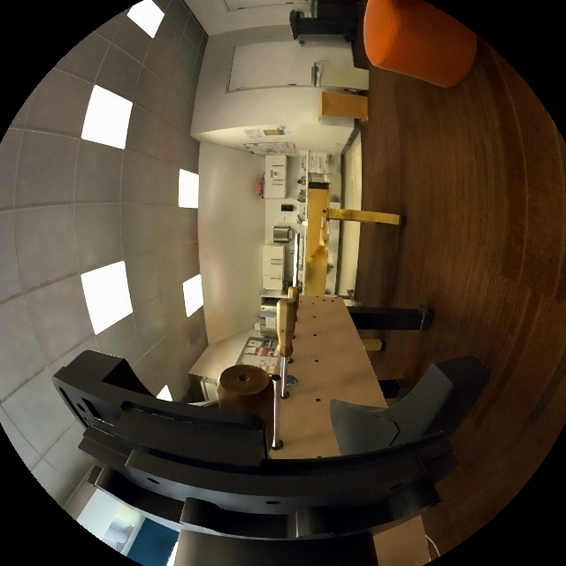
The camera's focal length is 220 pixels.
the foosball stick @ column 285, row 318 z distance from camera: 41 centimetres
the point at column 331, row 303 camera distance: 111 centimetres
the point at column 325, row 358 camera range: 64 centimetres
